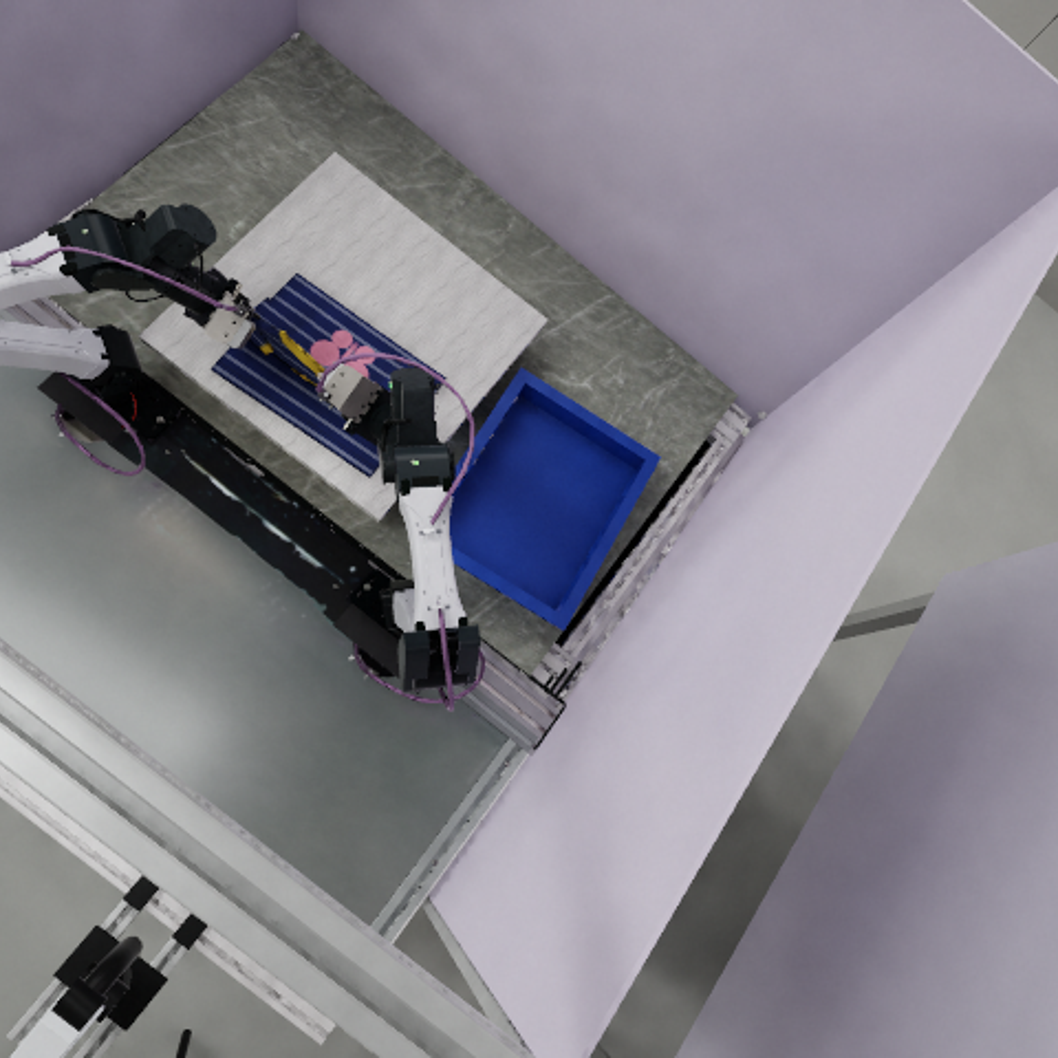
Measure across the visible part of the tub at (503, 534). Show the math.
Physical size ≈ 37.0 cm
Edge pixels: (487, 586), (592, 414)
Size in pixels = √((592 − 487)² + (586 − 414)²) = 202 px
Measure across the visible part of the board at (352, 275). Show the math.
Physical size ≈ 47.8 cm
Edge pixels: (271, 211), (493, 387)
Size in pixels = √((493 − 271)² + (387 − 211)²) = 283 px
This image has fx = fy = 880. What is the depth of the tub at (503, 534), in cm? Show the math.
Distance from the camera = focal length × physical size ÷ size in pixels = 880 × 37.0 ÷ 202 = 161.2 cm
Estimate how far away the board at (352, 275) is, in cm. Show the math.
Distance from the camera = focal length × physical size ÷ size in pixels = 880 × 47.8 ÷ 283 = 148.6 cm
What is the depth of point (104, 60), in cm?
134.8
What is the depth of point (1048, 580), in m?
1.48
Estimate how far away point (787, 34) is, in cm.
110.8
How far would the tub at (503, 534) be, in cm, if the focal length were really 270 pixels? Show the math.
Distance from the camera = focal length × physical size ÷ size in pixels = 270 × 37.0 ÷ 202 = 49.5 cm
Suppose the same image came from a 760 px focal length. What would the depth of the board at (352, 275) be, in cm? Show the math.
Distance from the camera = focal length × physical size ÷ size in pixels = 760 × 47.8 ÷ 283 = 128.4 cm
